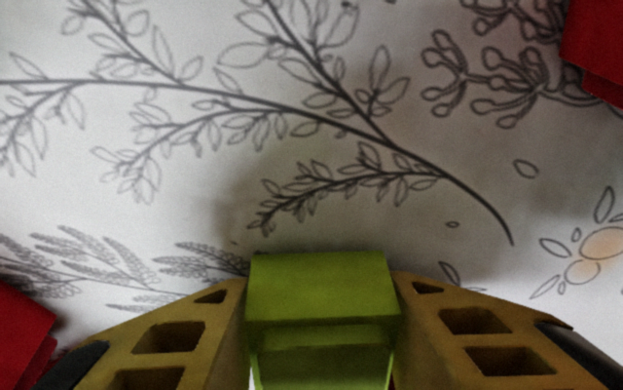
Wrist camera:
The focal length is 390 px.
Could you tell me how far apart the surface at (259, 15) and the surface at (517, 269) really are?
A: 4.3 cm B: 8.7 cm C: 17.6 cm D: 2.1 cm
=> B
Could you tell me how far apart the surface at (39, 16) and the surface at (334, 281) really are?
A: 3.4 cm B: 7.2 cm
=> B
Could you tell me how far apart the surface at (225, 261) and the surface at (588, 292) really are?
A: 9.9 cm B: 20.8 cm
=> A
